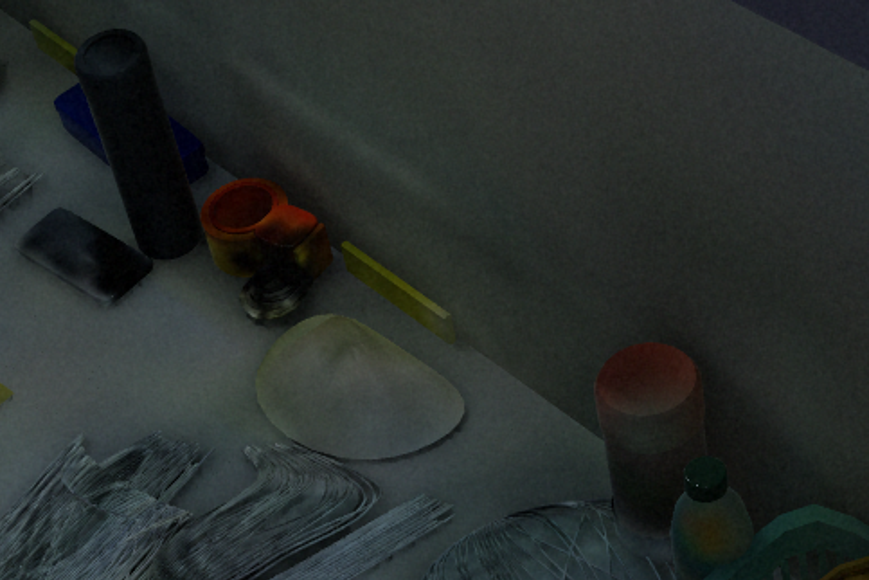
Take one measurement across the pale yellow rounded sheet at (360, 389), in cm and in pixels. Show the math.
Physical size ≈ 12.4 cm
Edges: (319, 452), (392, 342)
Size in pixels = √((392 − 319)² + (452 − 342)²) = 132 px
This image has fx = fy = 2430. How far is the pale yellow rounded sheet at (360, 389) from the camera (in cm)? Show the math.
Depth = focal length × physical size ÷ size in pixels = 2430 × 12.4 ÷ 132 = 228.3 cm
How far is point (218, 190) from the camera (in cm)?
231.1
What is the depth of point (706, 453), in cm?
190.2
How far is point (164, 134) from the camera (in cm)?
223.7
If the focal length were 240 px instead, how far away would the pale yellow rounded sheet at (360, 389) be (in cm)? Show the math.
Depth = focal length × physical size ÷ size in pixels = 240 × 12.4 ÷ 132 = 22.5 cm
